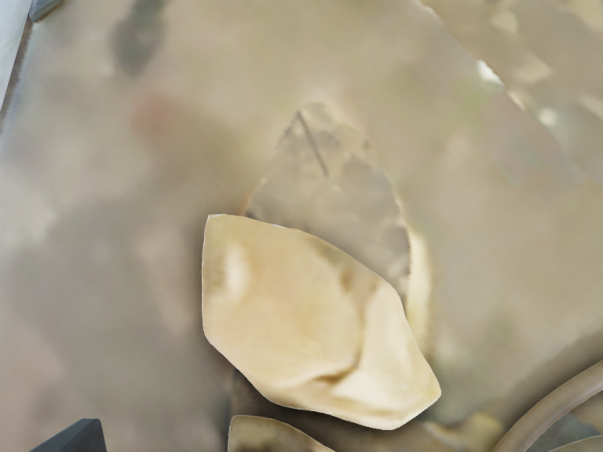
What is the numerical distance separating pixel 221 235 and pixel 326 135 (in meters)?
0.06

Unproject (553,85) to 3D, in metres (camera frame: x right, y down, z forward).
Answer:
(0.083, -0.046, 0.215)

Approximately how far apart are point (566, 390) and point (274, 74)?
0.441 ft

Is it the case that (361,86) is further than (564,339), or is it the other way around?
(361,86)

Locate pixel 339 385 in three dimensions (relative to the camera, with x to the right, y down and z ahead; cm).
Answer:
(1.0, 4.2, 17.2)

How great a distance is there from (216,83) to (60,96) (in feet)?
0.18

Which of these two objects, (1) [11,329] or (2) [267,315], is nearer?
(2) [267,315]

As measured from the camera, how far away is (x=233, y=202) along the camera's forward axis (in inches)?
8.23

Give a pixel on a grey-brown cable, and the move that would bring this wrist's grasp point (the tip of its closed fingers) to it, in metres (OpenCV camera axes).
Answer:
(520,440), offset (0.049, 0.019, 0.066)

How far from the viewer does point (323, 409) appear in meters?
0.18

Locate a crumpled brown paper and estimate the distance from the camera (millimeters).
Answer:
(338, 360), 166 millimeters

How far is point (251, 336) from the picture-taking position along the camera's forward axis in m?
0.17

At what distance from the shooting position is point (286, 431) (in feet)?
0.56

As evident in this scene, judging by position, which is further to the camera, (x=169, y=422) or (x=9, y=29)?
(x=9, y=29)

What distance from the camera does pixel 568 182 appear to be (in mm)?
204

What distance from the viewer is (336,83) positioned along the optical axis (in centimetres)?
22.1

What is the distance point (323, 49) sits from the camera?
0.740 ft

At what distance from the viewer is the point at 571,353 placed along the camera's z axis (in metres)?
0.19

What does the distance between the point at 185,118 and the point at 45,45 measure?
0.203 feet
